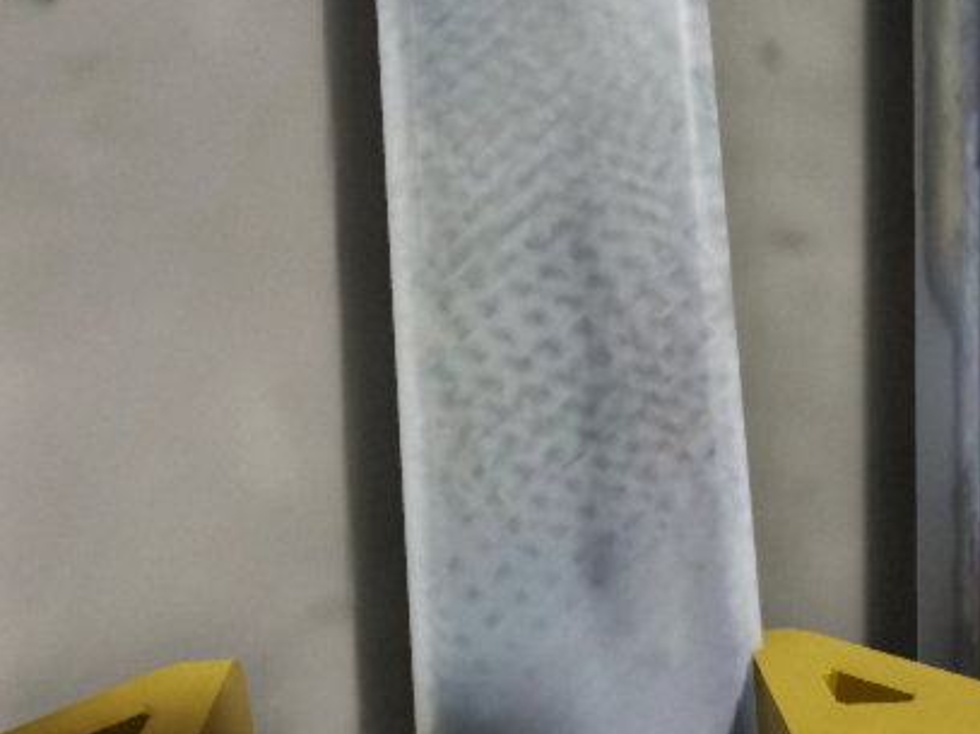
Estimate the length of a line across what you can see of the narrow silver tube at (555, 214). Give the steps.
True size ≈ 2.3 cm
Edge pixels: (388, 223), (727, 205)
Apparent size = √((727 - 388)² + (223 - 205)²) = 339 px
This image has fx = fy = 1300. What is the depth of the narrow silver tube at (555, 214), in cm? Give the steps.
Depth = focal length · true size / apparent size = 1300 · 2.3 / 339 = 8.8 cm
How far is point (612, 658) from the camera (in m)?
0.085
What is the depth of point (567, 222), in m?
0.089
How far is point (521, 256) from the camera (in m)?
0.089
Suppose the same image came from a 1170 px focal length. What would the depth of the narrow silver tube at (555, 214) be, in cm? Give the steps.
Depth = focal length · true size / apparent size = 1170 · 2.3 / 339 = 7.9 cm
